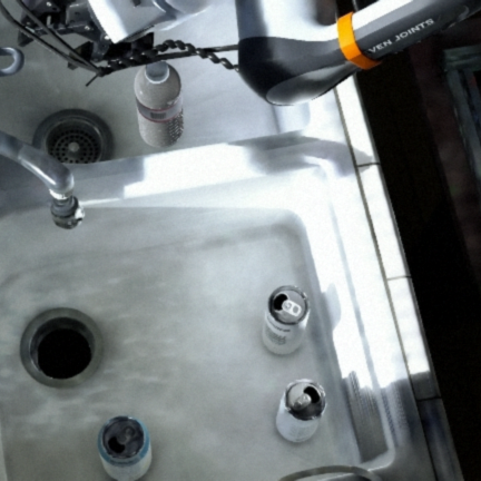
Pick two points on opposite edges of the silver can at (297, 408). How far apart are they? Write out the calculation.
Physical size ≈ 5.4 cm
Edges: (280, 400), (320, 419)
Size in pixels = √((320 − 280)² + (419 − 400)²) = 44 px
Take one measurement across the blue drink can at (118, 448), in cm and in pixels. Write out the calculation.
Physical size ≈ 6.5 cm
Edges: (97, 448), (150, 448)
Size in pixels = 150 − 97 = 53 px
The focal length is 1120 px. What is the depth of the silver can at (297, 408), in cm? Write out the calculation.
Depth = focal length × physical size ÷ size in pixels = 1120 × 5.4 ÷ 44 = 137.5 cm
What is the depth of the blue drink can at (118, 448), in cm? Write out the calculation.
Depth = focal length × physical size ÷ size in pixels = 1120 × 6.5 ÷ 53 = 137.4 cm
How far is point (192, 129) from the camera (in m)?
1.639
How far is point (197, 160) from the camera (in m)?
1.414
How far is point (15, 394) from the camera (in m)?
1.535
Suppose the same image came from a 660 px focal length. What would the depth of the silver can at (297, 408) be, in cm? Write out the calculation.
Depth = focal length × physical size ÷ size in pixels = 660 × 5.4 ÷ 44 = 81.0 cm
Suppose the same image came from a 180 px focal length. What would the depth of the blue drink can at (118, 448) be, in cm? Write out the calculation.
Depth = focal length × physical size ÷ size in pixels = 180 × 6.5 ÷ 53 = 22.1 cm
